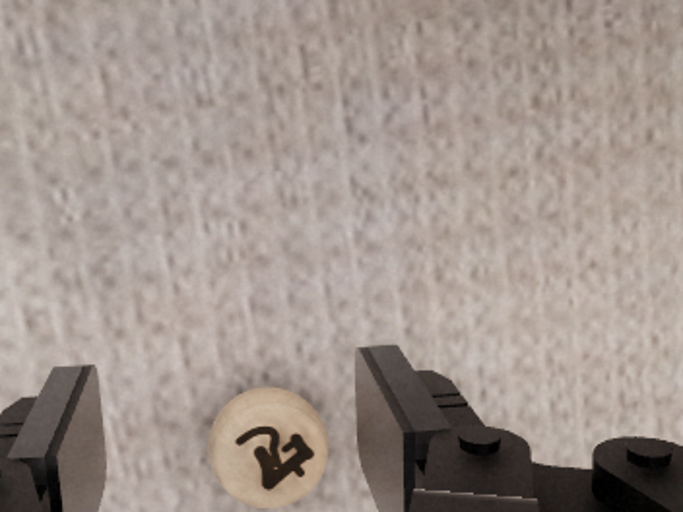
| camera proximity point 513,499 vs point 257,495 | point 513,499 |
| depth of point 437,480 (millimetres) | 106 |
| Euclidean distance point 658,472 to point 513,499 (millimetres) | 24 |
